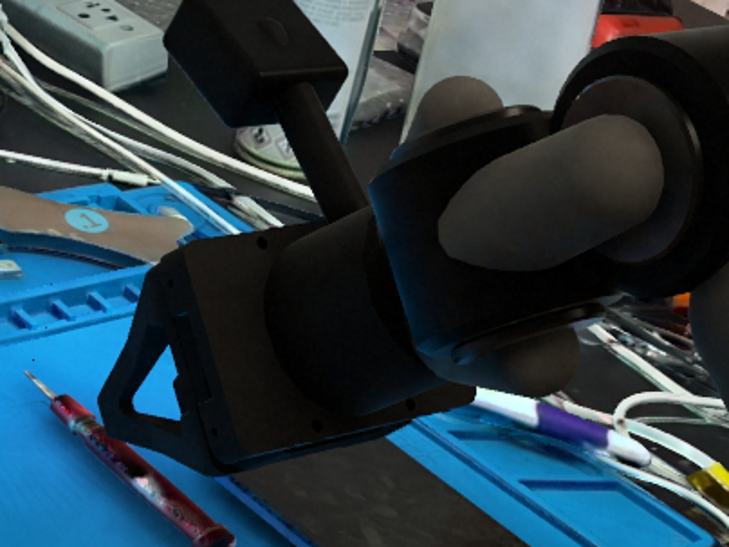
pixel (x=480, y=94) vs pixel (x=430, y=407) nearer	pixel (x=480, y=94)
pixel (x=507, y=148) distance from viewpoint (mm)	548
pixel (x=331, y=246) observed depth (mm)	629
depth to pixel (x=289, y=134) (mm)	657
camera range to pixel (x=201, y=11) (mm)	659
